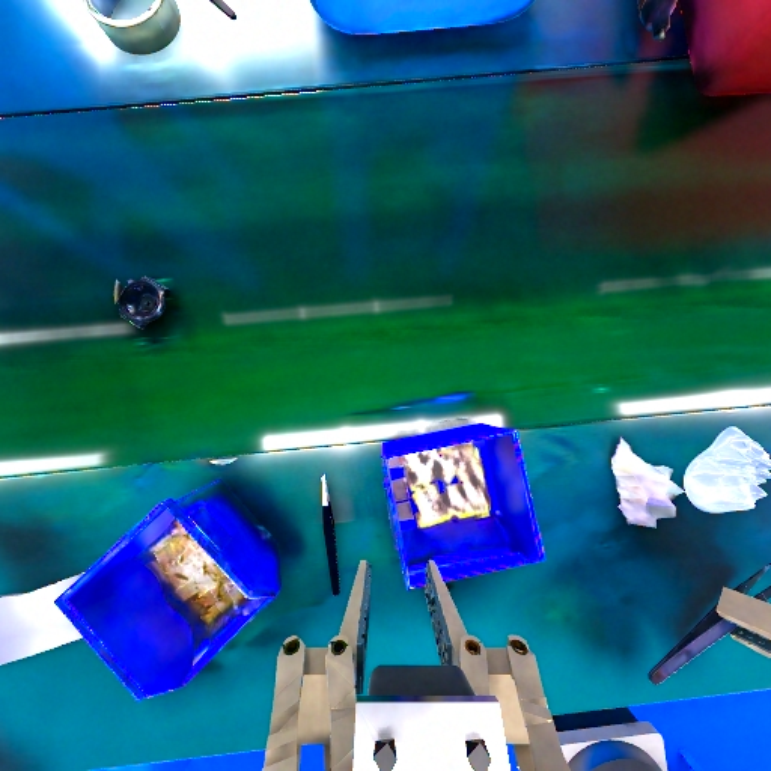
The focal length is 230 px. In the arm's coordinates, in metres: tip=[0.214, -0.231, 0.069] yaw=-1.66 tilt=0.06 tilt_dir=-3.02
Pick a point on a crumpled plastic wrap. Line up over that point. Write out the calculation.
Crumpled plastic wrap: pixel (737, 469)
Going straight down, the gripper lands at: (395, 547)
Gap right in the picture ≈ 0.341 m
Gap up in the picture ≈ 0.047 m
Picture right, in the arm's axes = (cos(yaw), sin(yaw)) = (cos(-1.66), sin(-1.66)) = (-0.089, -0.996)
Picture up, in the arm's axes = (-sin(yaw), cos(yaw)) = (0.996, -0.089)
Move = gap right × picture right + gap up × picture up = 0.341 × (-0.089, -0.996) + 0.047 × (0.996, -0.089) = (0.016, -0.344) m
Goal = tip + move = (0.214, -0.231) + (0.016, -0.344) = (0.230, -0.575) m
Length of the move = √(0.016² + (-0.344)²) = 0.344 m
Lined up already (within 0.02 m)? 0.344 ≥ 0.02, so no
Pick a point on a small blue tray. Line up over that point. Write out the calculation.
Small blue tray: pixel (517, 527)
Going straight down, the gripper lands at: (395, 547)
Gap right in the picture ≈ 0.110 m
Gap up in the picture ≈ 0.001 m
Picture right, in the arm's axes = (cos(yaw), sin(yaw)) = (cos(-1.66), sin(-1.66)) = (-0.089, -0.996)
Picture up, in the arm's axes = (-sin(yaw), cos(yaw)) = (0.996, -0.089)
Move = gap right × picture right + gap up × picture up = 0.110 × (-0.089, -0.996) + 0.001 × (0.996, -0.089) = (-0.009, -0.110) m
Goal = tip + move = (0.214, -0.231) + (-0.009, -0.110) = (0.205, -0.341) m
Length of the move = √((-0.009)² + (-0.110)²) = 0.110 m
Lined up already (within 0.02 m)? 0.110 ≥ 0.02, so no
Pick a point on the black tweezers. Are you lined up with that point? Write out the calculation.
Black tweezers: pixel (333, 553)
Going straight down, the gripper lands at: (395, 547)
Gap right in the picture ≈ -0.059 m
Gap up in the picture ≈ -0.036 m
Picture right, in the arm's axes = (cos(yaw), sin(yaw)) = (cos(-1.66), sin(-1.66)) = (-0.089, -0.996)
Picture up, in the arm's axes = (-sin(yaw), cos(yaw)) = (0.996, -0.089)
Move = gap right × picture right + gap up × picture up = -0.059 × (-0.089, -0.996) + (-0.036) × (0.996, -0.089) = (-0.031, 0.062) m
Goal = tip + move = (0.214, -0.231) + (-0.031, 0.062) = (0.183, -0.169) m
Length of the move = √((-0.031)² + 0.062²) = 0.069 m
Lined up (within 0.02 m)? 0.069 ≥ 0.02, so no
